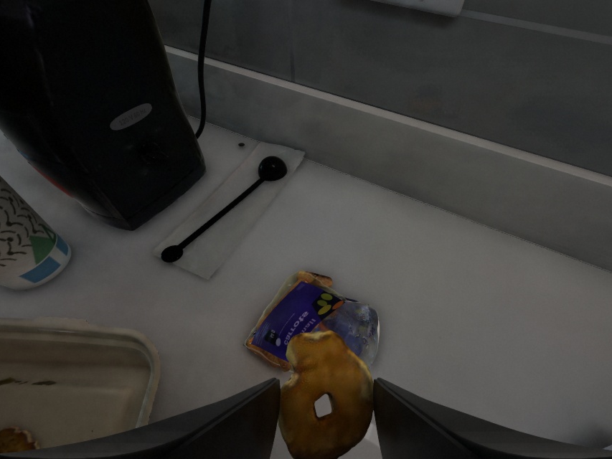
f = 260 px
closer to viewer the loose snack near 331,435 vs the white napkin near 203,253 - The loose snack
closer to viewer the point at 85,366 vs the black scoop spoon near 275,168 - The point at 85,366
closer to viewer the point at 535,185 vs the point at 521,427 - The point at 521,427
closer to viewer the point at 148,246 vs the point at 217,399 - The point at 217,399
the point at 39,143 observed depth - 245 millimeters
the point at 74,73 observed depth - 224 millimeters
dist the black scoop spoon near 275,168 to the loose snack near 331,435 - 332 millimeters
